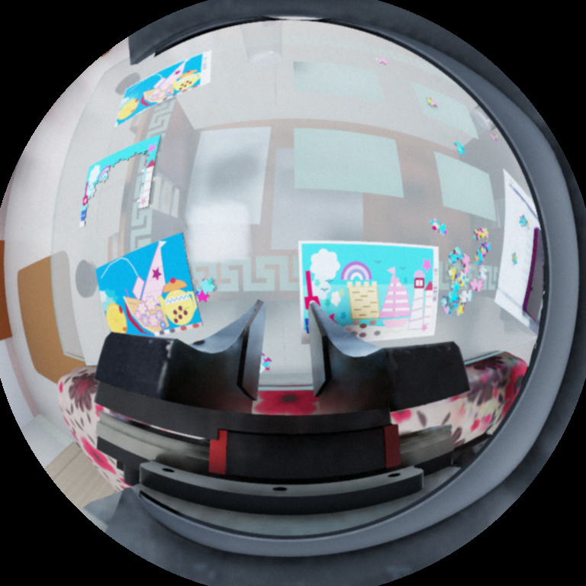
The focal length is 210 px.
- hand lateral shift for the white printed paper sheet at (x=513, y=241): right by 0.36 m
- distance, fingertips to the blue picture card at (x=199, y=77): 0.34 m
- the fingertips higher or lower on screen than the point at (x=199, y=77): lower
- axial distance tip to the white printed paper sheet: 0.10 m
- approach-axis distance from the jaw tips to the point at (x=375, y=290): 0.04 m
